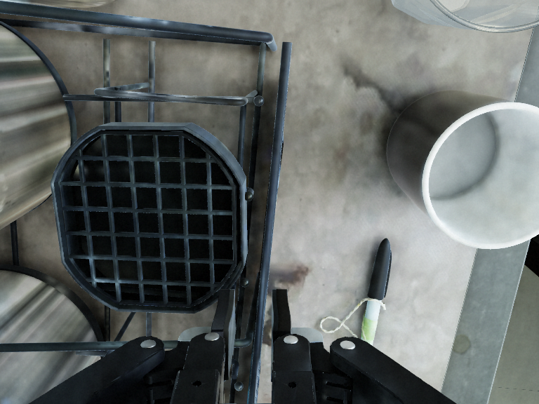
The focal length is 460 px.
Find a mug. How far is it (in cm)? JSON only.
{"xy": [489, 147], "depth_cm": 33.3}
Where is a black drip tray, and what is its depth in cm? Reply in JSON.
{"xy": [92, 281], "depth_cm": 26.3}
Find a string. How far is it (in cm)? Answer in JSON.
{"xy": [371, 299], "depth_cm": 36.5}
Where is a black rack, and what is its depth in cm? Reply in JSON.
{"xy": [173, 34], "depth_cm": 31.5}
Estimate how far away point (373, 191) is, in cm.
35.3
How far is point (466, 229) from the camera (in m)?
0.279
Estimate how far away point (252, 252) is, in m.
0.372
